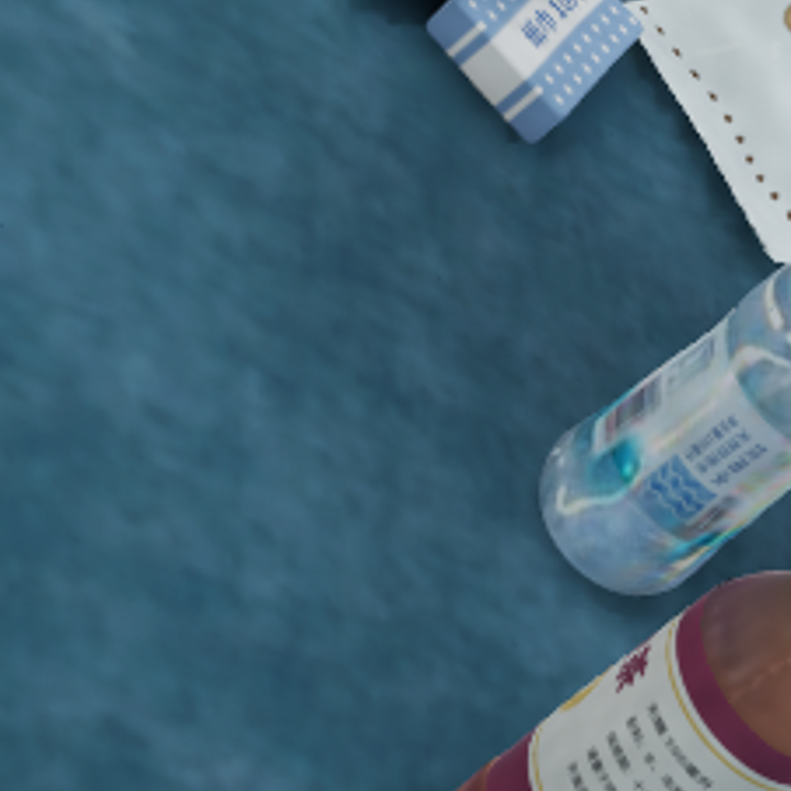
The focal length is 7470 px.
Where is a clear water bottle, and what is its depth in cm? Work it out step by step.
Location: (663, 467)
Opposite edges: (672, 359), (778, 496)
Apparent size = √((778 - 672)² + (496 - 359)²) = 173 px
Real size ≈ 5.4 cm
Depth = focal length × real size / apparent size = 7470 × 5.4 / 173 = 233.2 cm
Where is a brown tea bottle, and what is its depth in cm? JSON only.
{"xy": [747, 649], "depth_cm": 215.3}
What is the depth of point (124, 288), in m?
2.290
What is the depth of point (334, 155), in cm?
239.9
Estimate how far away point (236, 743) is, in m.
2.206
